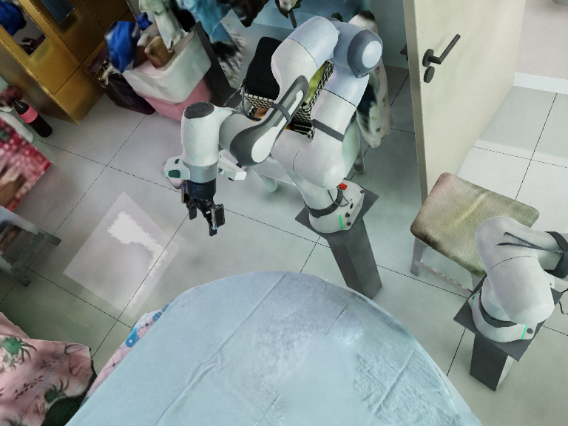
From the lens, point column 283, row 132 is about 1.44m away.
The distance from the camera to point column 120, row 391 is 1.58m.
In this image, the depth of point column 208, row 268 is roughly 2.62m.
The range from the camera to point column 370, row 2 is 2.58m.
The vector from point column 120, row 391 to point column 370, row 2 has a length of 2.18m.
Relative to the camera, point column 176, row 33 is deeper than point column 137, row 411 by 1.02m.
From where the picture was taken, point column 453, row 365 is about 2.03m away.
